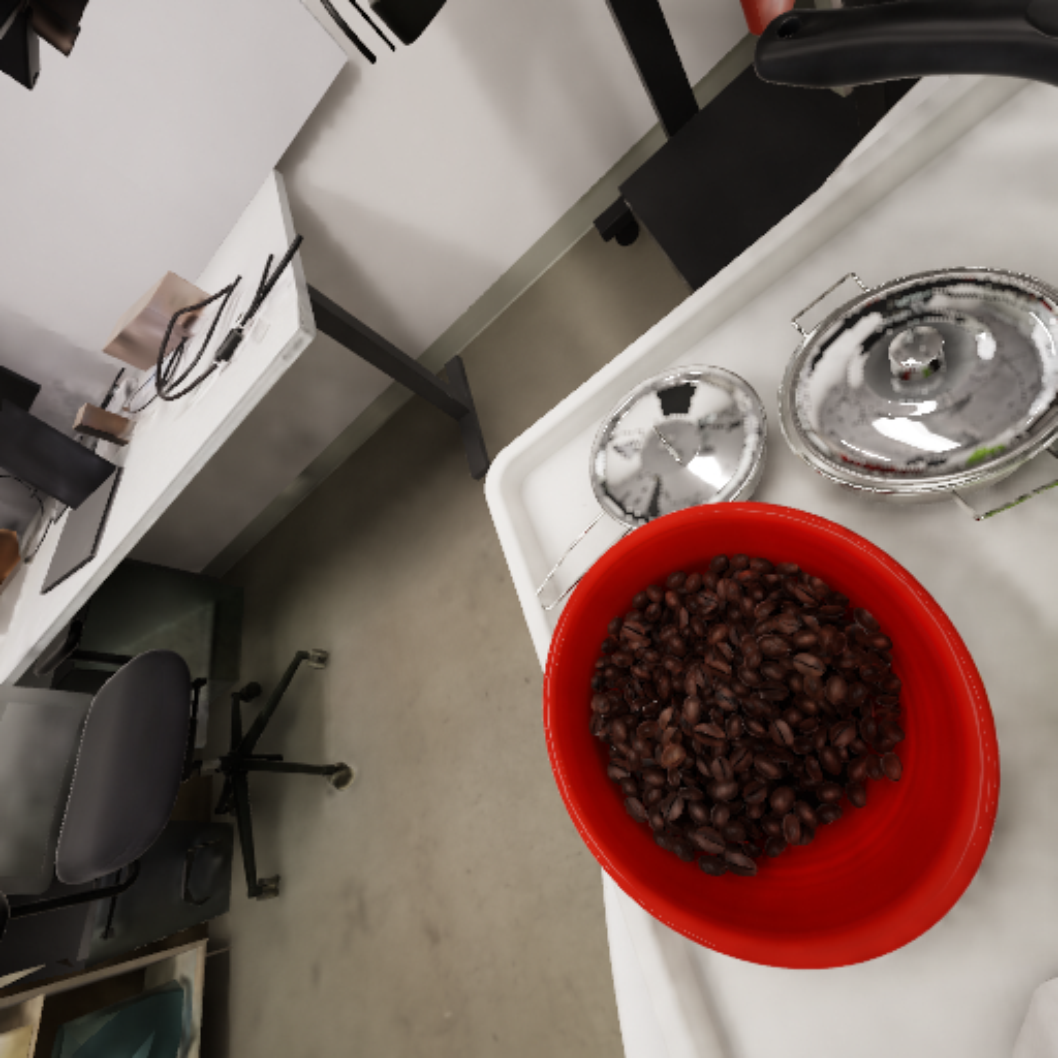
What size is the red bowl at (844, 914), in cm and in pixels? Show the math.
Real span ≈ 15.7 cm
Edges: (771, 504), (771, 966)
Apparent span = 966 - 504 = 462 px
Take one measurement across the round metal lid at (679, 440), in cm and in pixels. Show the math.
Real span ≈ 9.8 cm
Edges: (589, 466), (766, 417)
Apparent span = sqrt((766 - 589)^2 + (466 - 417)^2) = 184 px
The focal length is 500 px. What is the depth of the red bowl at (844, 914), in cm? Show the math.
Depth = focal length * real span / apparent span = 500 * 15.7 / 462 = 17.0 cm
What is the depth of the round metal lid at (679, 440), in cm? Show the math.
Depth = focal length * real span / apparent span = 500 * 9.8 / 184 = 26.6 cm
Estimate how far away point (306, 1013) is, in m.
1.30
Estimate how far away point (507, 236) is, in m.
1.53
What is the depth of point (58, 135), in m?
1.07
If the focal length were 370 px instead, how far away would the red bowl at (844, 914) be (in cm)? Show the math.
Depth = focal length * real span / apparent span = 370 * 15.7 / 462 = 12.6 cm
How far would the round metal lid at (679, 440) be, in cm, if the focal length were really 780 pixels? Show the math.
Depth = focal length * real span / apparent span = 780 * 9.8 / 184 = 41.5 cm
